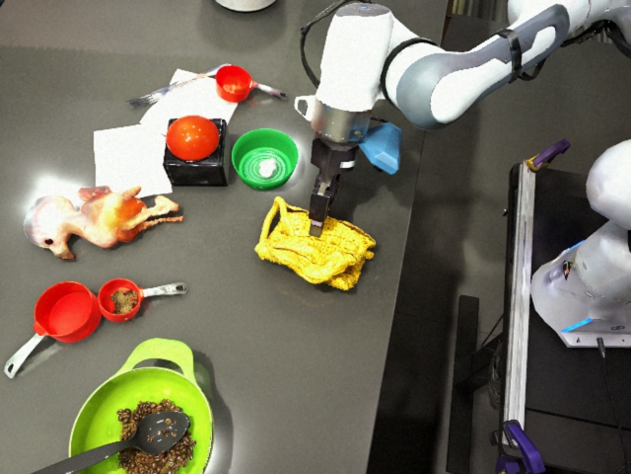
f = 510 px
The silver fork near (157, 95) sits 1.024 meters from the camera.
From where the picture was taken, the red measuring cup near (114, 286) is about 0.833 meters away.
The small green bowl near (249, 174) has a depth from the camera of 0.949 meters.
